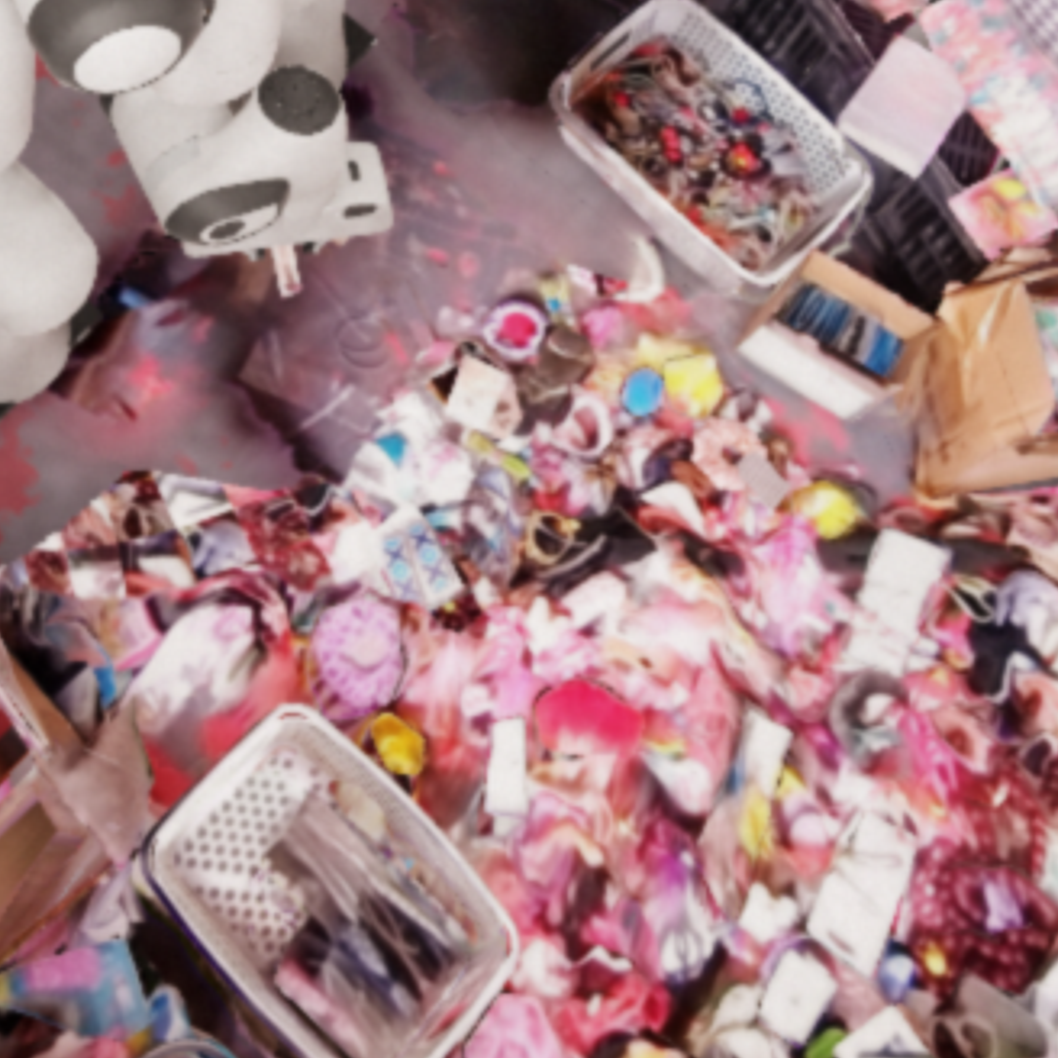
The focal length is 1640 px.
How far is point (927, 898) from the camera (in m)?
1.454
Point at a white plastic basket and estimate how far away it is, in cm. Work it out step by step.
Pixel: (233, 869)
Opposite edges: (200, 774), (461, 1035)
Span in the image = √((461 − 200)² + (1035 − 774)²) = 369 px
Physical span ≈ 30.6 cm
Distance from the camera = focal length × physical span / span in the image = 1640 × 30.6 / 369 = 136.0 cm
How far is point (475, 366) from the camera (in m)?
1.606
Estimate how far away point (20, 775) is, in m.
1.296
